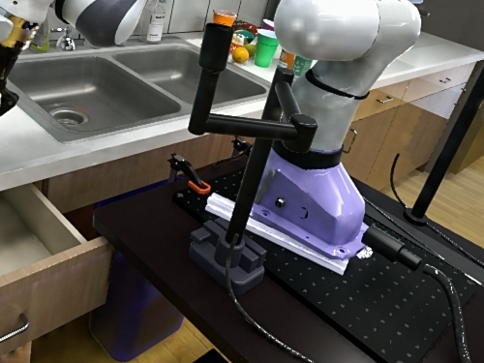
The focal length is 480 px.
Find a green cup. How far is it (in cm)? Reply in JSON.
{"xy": [263, 54], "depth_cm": 170.3}
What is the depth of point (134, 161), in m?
1.144
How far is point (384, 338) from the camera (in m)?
0.671
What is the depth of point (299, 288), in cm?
73.1
